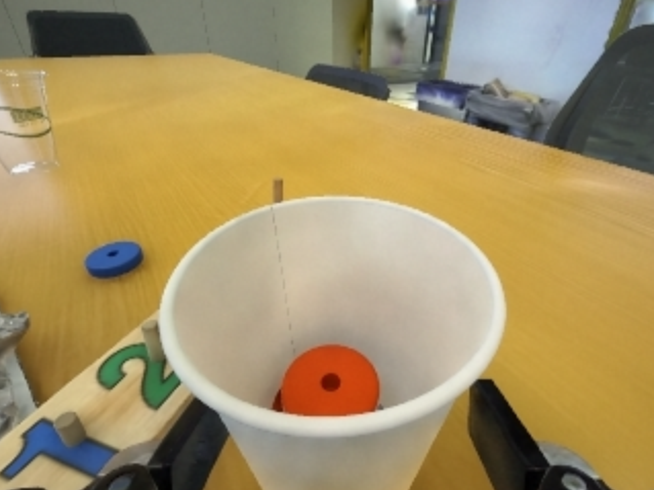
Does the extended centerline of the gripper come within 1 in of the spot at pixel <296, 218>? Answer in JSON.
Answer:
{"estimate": false}
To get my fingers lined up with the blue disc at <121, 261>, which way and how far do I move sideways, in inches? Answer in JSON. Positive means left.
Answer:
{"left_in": 6.7}
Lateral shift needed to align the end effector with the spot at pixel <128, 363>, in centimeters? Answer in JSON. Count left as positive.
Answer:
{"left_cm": 10.4}
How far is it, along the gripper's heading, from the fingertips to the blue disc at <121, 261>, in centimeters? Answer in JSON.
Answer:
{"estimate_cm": 12.5}
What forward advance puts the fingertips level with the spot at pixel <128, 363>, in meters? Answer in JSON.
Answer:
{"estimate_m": 0.027}
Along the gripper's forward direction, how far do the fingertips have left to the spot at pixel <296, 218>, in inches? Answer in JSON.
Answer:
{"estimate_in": 0.3}
